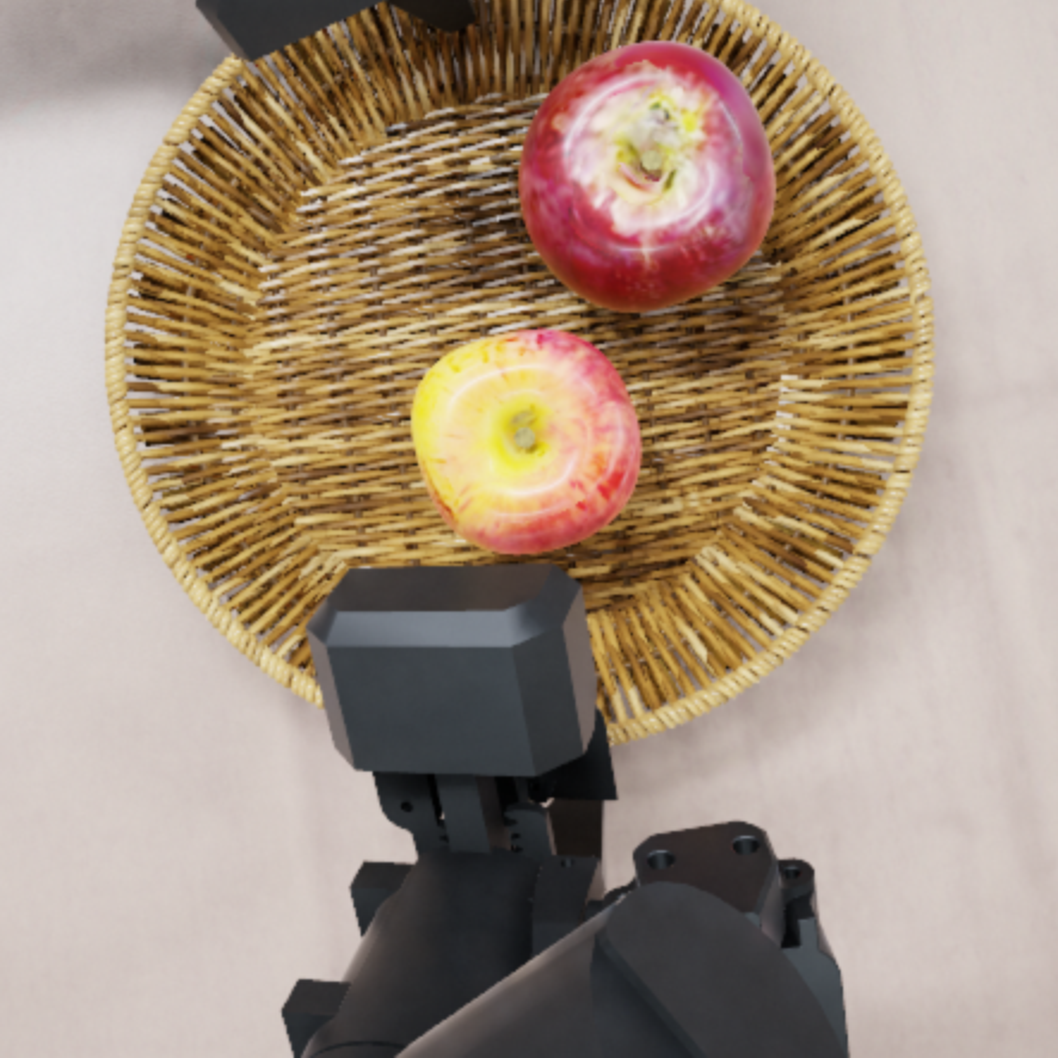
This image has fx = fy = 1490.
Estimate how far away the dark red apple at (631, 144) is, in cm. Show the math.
Physical span: about 7.5 cm
Edges: (596, 57), (693, 298)
Span in the image = sqrt((693 - 596)^2 + (298 - 57)^2) = 260 px
Distance = focal length * physical span / span in the image = 1490 * 7.5 / 260 = 43.0 cm
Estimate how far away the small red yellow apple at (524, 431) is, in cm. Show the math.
Physical span: about 6.4 cm
Edges: (493, 336), (563, 546)
Span in the image = sqrt((563 - 493)^2 + (546 - 336)^2) = 221 px
Distance = focal length * physical span / span in the image = 1490 * 6.4 / 221 = 43.1 cm
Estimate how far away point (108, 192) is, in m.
0.52
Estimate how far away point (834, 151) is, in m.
0.46
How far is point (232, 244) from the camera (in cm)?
49.1
